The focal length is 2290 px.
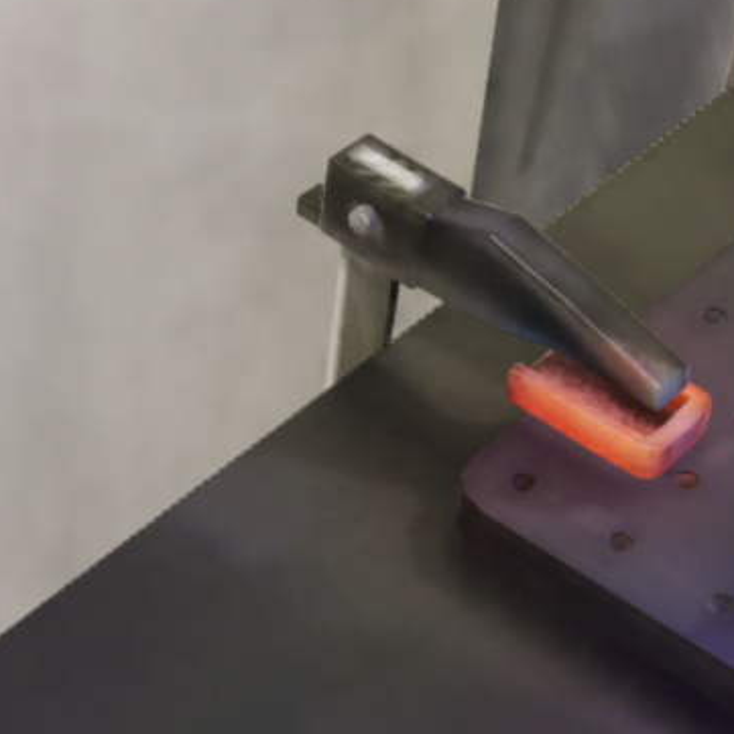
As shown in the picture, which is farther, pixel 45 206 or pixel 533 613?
pixel 45 206

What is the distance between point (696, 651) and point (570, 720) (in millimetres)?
29

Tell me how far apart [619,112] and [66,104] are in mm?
492

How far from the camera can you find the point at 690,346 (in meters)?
0.53

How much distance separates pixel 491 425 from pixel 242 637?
87 mm

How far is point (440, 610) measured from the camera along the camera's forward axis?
0.48 meters

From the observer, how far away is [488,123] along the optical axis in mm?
1236

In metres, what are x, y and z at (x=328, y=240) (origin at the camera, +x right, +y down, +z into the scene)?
(-0.018, -0.058, 1.066)

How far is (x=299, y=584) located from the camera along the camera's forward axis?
0.48m

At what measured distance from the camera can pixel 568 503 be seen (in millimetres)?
492

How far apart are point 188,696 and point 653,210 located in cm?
20.1

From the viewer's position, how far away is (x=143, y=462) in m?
1.07

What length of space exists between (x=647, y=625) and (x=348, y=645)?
61 millimetres

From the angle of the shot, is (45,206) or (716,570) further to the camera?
(45,206)

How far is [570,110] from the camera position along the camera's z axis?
1279mm

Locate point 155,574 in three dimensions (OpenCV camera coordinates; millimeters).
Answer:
(-45, 44, 484)

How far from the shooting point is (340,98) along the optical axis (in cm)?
101.2

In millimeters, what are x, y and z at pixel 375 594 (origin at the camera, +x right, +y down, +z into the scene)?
(2, 48, 485)

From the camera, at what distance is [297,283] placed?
3.510ft

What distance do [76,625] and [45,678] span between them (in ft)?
0.05
